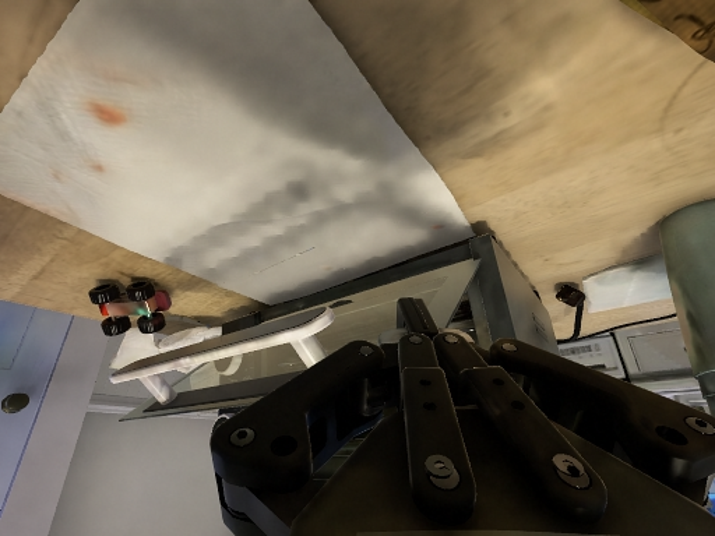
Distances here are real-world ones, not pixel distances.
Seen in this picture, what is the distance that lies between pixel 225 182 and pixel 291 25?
0.406ft

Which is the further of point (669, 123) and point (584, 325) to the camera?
point (584, 325)

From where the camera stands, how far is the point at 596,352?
1315 millimetres

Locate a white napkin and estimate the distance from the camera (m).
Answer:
(654,279), 0.423 m

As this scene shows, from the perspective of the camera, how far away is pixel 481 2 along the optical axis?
0.520 feet

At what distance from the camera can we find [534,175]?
260mm

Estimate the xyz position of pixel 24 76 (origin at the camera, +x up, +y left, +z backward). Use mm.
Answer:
(99, 172, -186)

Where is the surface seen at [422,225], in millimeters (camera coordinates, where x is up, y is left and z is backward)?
(37, -57, -313)

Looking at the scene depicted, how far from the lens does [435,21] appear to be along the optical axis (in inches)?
6.51

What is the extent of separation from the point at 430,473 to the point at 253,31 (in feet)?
0.618

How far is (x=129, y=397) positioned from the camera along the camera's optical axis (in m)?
1.372

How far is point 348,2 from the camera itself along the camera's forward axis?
6.21 inches

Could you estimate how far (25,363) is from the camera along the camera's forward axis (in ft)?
3.824

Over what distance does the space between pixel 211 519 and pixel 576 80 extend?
1.851m

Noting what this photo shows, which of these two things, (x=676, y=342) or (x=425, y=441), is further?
(x=676, y=342)

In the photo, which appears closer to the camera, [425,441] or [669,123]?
[425,441]

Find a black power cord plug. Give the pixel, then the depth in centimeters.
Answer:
(573,300), 42.3 centimeters

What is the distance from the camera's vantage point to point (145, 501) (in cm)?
131.5
